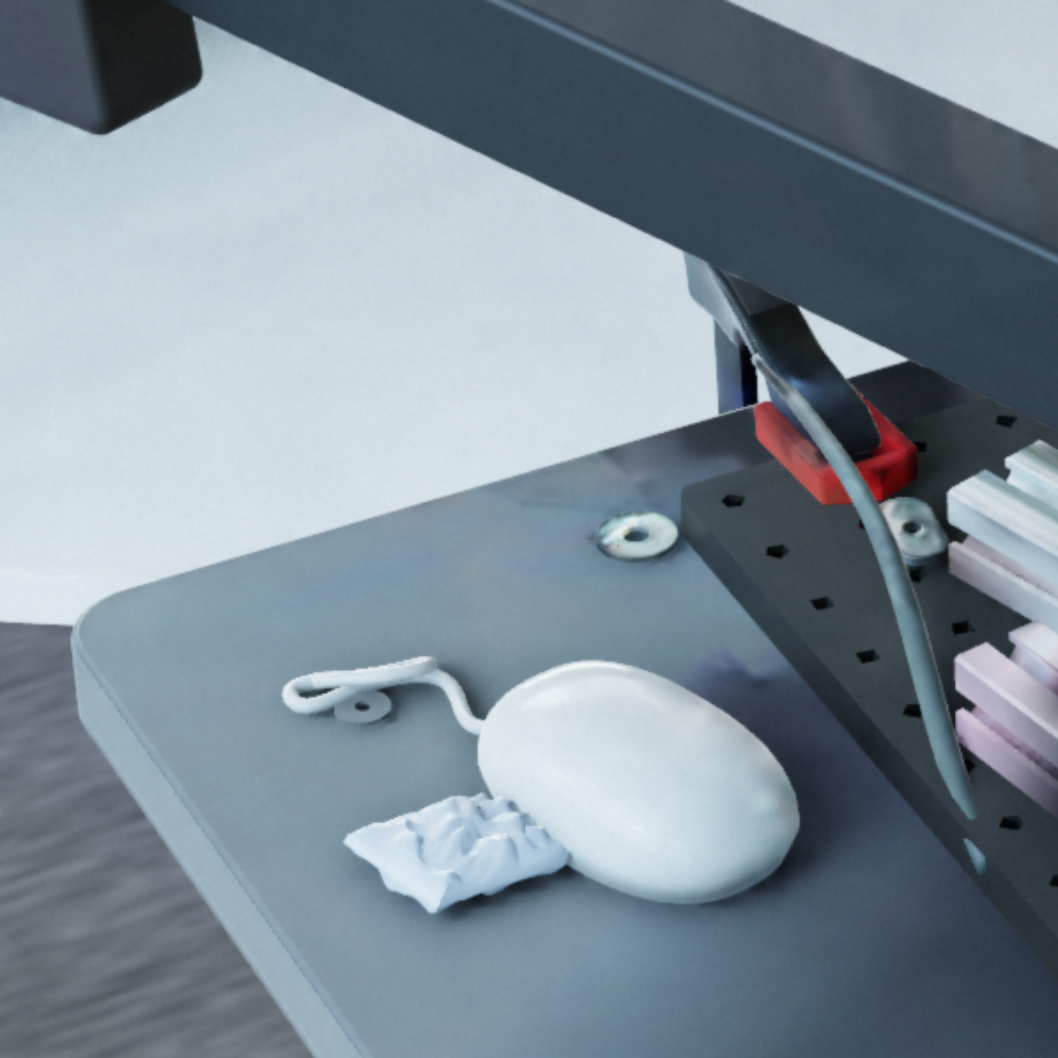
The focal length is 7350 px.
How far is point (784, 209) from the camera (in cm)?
124.1
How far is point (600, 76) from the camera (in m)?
1.262
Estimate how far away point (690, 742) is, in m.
1.726
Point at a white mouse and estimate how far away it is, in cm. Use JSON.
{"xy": [667, 834], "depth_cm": 171.3}
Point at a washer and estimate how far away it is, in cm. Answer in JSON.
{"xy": [653, 526], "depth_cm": 184.9}
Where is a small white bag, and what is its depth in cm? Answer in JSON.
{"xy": [439, 835], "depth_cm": 173.2}
